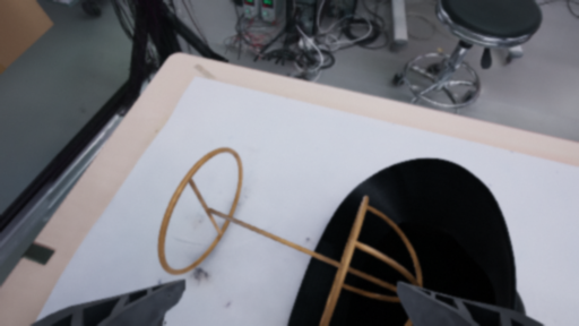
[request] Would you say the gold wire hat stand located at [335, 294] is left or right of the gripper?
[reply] Right
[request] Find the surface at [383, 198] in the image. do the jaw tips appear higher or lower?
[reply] Lower
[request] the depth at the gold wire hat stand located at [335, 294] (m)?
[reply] 0.237 metres
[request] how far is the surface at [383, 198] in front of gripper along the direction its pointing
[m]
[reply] 0.258 metres
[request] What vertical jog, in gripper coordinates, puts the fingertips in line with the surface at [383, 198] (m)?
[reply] 0.015 metres down
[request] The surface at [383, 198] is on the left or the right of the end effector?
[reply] Right
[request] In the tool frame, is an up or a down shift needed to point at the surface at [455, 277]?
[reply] Down
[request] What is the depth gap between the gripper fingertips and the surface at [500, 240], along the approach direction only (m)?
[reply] 0.078 metres
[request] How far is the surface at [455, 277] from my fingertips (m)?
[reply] 0.308 metres
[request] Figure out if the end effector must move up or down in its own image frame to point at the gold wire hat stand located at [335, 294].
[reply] Down
